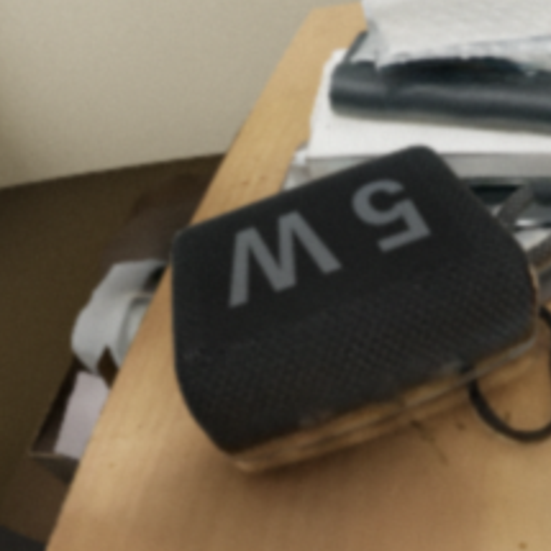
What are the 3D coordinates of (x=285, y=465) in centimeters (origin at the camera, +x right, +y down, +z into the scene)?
(0.2, 5.1, 12.9)

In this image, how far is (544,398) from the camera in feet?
0.390

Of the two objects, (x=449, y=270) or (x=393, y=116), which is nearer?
(x=449, y=270)

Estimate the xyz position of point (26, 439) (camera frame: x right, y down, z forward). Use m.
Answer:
(-0.602, 0.399, 1.063)

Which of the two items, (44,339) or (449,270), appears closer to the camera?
(449,270)

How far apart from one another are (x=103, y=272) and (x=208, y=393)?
0.932 meters

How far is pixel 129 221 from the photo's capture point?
3.491 ft

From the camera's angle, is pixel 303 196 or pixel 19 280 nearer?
pixel 303 196

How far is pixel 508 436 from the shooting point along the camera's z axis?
0.112 m

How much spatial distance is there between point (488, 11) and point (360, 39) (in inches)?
2.30

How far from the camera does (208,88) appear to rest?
1.621 m

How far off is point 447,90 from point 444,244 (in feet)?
0.292

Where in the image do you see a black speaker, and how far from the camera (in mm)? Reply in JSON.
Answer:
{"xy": [401, 252], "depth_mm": 115}

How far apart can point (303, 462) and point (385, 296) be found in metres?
0.053

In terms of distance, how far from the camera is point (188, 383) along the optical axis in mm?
110

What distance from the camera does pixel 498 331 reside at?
109 millimetres

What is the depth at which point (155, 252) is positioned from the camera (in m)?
0.933

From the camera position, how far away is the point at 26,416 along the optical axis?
3.661 feet
